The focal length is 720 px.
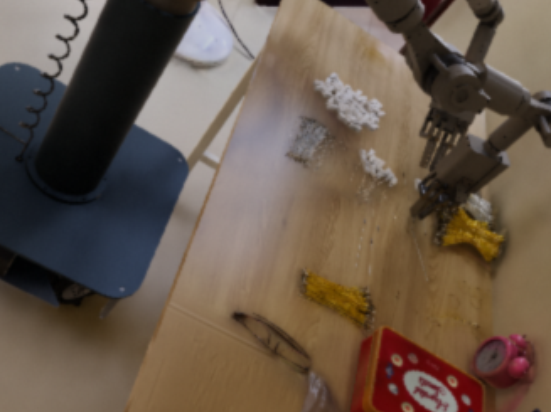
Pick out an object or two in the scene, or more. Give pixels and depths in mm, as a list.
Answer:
- small plastic pouch (315,406): 1024 mm
- pink alarm clock (499,362): 1210 mm

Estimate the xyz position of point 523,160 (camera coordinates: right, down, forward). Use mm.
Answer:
(552, -100, 1577)

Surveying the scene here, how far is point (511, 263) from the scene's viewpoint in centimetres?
141.3

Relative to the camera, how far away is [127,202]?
1.732m

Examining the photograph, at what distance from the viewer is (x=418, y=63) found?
0.972 meters

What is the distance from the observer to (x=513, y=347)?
3.955ft

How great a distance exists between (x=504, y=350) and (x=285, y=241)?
1.391ft

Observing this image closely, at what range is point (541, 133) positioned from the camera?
116.4 cm

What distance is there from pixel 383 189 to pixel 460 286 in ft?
0.807

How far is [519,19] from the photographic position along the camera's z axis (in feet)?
6.515

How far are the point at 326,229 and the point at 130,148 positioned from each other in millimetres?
754

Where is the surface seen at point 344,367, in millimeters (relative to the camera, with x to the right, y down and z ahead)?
(109, 253, 1104)

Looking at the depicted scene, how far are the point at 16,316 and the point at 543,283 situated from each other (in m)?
1.175

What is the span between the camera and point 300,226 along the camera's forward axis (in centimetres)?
124.4

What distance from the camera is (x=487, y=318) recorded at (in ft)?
4.475
